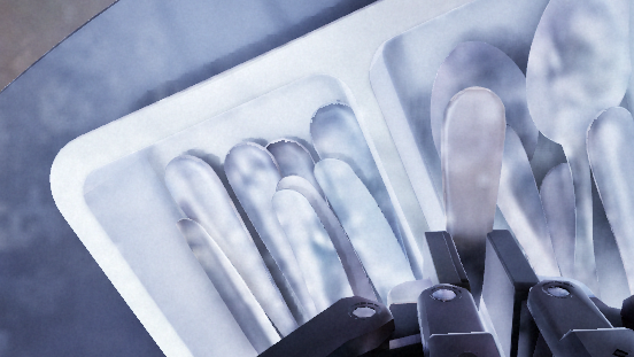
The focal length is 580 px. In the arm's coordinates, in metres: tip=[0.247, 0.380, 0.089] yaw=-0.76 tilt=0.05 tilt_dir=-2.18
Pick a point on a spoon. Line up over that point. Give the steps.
Spoon: pixel (617, 193)
Where the gripper would land: (438, 189)
Gap right in the image ≈ 0.064 m
Gap up in the image ≈ 0.000 m
Image right, in the arm's axes = (cos(yaw), sin(yaw)) = (cos(-0.76), sin(-0.76)) = (0.725, -0.689)
Image up, in the arm's axes = (-sin(yaw), cos(yaw)) = (0.689, 0.725)
Move = gap right × image right + gap up × image up = 0.064 × (0.725, -0.689) + 0.000 × (0.689, 0.725) = (0.046, -0.044) m
Target = tip + move = (0.247, 0.380) + (0.046, -0.044) = (0.293, 0.336) m
Distance to move = √(0.046² + (-0.044)²) = 0.064 m
Lined up already (within 0.02 m)? 0.064 ≥ 0.02, so no
